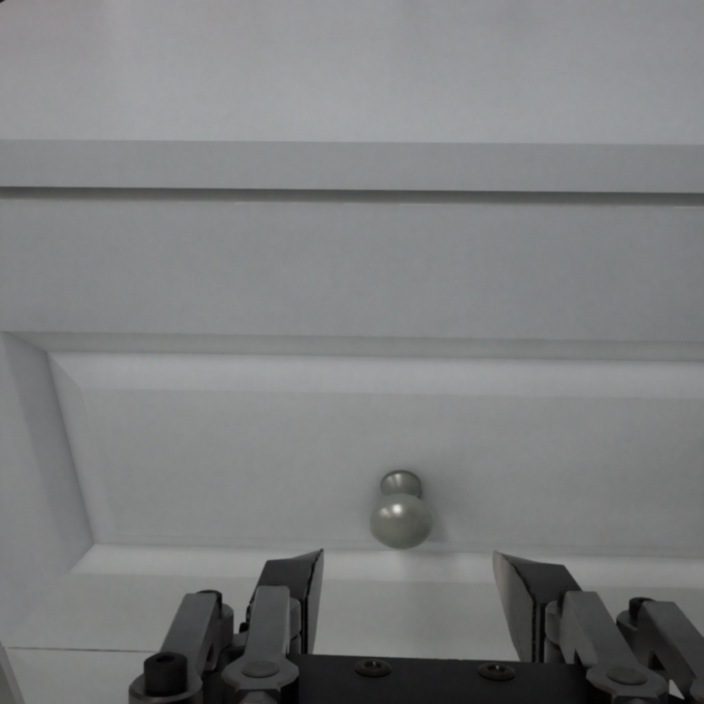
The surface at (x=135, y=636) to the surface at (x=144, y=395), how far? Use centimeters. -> about 14 centimeters
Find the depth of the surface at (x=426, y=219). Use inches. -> about 10 inches
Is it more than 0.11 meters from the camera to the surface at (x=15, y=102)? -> yep
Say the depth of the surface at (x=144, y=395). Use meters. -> about 0.30 meters
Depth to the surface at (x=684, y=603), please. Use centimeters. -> about 35 centimeters
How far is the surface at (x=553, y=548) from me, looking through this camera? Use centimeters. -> about 34 centimeters
